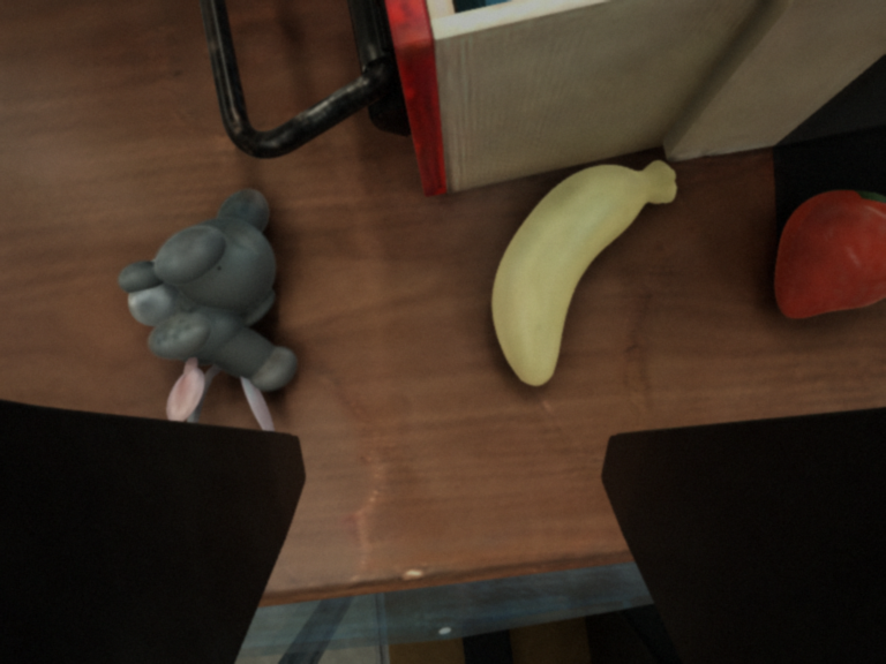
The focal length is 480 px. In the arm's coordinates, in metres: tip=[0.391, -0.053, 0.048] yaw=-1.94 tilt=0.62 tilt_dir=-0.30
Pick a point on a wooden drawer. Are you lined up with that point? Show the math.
Wooden drawer: pixel (510, 90)
Where the gripper would land if it went straight down: (459, 426)
Offset right in the image ≈ 0.016 m
Offset up in the image ≈ 0.097 m
Image right, in the arm's axes = (cos(yaw), sin(yaw)) = (cos(-1.94), sin(-1.94)) = (-0.361, -0.933)
Image up, in the arm's axes = (-sin(yaw), cos(yaw)) = (0.933, -0.361)
Move = offset right × image right + offset up × image up = 0.016 × (-0.361, -0.933) + 0.097 × (0.933, -0.361) = (0.085, -0.050) m
Goal = tip + move = (0.391, -0.053) + (0.085, -0.050) = (0.476, -0.103) m
Length of the move = √(0.085² + (-0.050)²) = 0.099 m
Lined up (within 0.02 m)? 0.099 ≥ 0.02, so no
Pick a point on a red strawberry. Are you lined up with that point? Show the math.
Red strawberry: pixel (817, 277)
Where the gripper would land if it went straight down: (459, 426)
Offset right in the image ≈ 0.119 m
Offset up in the image ≈ 0.052 m
Image right, in the arm's axes = (cos(yaw), sin(yaw)) = (cos(-1.94), sin(-1.94)) = (-0.361, -0.933)
Image up, in the arm's axes = (-sin(yaw), cos(yaw)) = (0.933, -0.361)
Move = offset right × image right + offset up × image up = 0.119 × (-0.361, -0.933) + 0.052 × (0.933, -0.361) = (0.006, -0.130) m
Goal = tip + move = (0.391, -0.053) + (0.006, -0.130) = (0.397, -0.183) m
Length of the move = √(0.006² + (-0.130)²) = 0.130 m
Lined up (within 0.02 m)? 0.130 ≥ 0.02, so no
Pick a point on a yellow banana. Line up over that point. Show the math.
Yellow banana: pixel (522, 283)
Where the gripper would land if it went straight down: (459, 426)
Offset right in the image ≈ 0.022 m
Offset up in the image ≈ 0.050 m
Image right, in the arm's axes = (cos(yaw), sin(yaw)) = (cos(-1.94), sin(-1.94)) = (-0.361, -0.933)
Image up, in the arm's axes = (-sin(yaw), cos(yaw)) = (0.933, -0.361)
Move = offset right × image right + offset up × image up = 0.022 × (-0.361, -0.933) + 0.050 × (0.933, -0.361) = (0.039, -0.039) m
Goal = tip + move = (0.391, -0.053) + (0.039, -0.039) = (0.430, -0.092) m
Length of the move = √(0.039² + (-0.039)²) = 0.055 m
Lined up already (within 0.02 m)? 0.055 ≥ 0.02, so no
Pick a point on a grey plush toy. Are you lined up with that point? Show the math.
Grey plush toy: pixel (216, 317)
Where the gripper would land if it went straight down: (459, 426)
Offset right in the image ≈ -0.083 m
Offset up in the image ≈ 0.039 m
Image right, in the arm's axes = (cos(yaw), sin(yaw)) = (cos(-1.94), sin(-1.94)) = (-0.361, -0.933)
Image up, in the arm's axes = (-sin(yaw), cos(yaw)) = (0.933, -0.361)
Move = offset right × image right + offset up × image up = -0.083 × (-0.361, -0.933) + 0.039 × (0.933, -0.361) = (0.066, 0.063) m
Goal = tip + move = (0.391, -0.053) + (0.066, 0.063) = (0.457, 0.010) m
Length of the move = √(0.066² + 0.063²) = 0.091 m
Lined up (within 0.02 m)? 0.091 ≥ 0.02, so no
